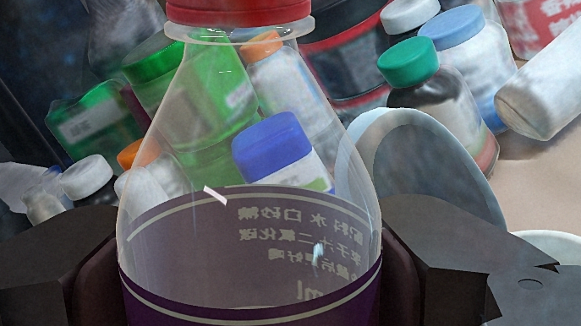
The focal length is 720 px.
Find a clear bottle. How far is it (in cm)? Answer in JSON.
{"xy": [200, 207], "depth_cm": 15.0}
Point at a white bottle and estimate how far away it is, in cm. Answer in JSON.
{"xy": [561, 89], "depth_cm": 51.2}
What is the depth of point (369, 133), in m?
0.267
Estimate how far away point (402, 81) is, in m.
0.504
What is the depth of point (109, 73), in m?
0.830
